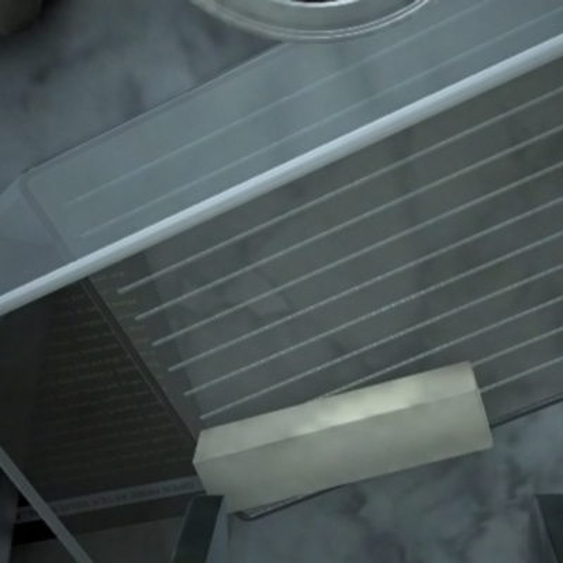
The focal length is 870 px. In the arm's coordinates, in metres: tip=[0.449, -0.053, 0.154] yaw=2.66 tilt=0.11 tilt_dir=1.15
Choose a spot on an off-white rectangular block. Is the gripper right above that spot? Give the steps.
Off-white rectangular block: at (346, 435)
Spot straight below the gripper: (371, 301)
Gap right in the picture: about -0.008 m
Gap up in the picture: about -0.038 m
Picture right, in the arm's axes = (cos(yaw), sin(yaw)) = (cos(2.66), sin(2.66)) = (-0.886, 0.463)
Picture up, in the arm's axes = (-sin(yaw), cos(yaw)) = (-0.463, -0.886)
Move = gap right * picture right + gap up * picture up = -0.008 * (-0.886, 0.463) + (-0.038) * (-0.463, -0.886) = (0.025, 0.030) m
Goal = tip + move = (0.449, -0.053) + (0.025, 0.030) = (0.474, -0.023) m
Distance to move = sqrt(0.025^2 + 0.030^2) = 0.039 m
Lined up (within 0.02 m)? 0.039 >= 0.02, so no
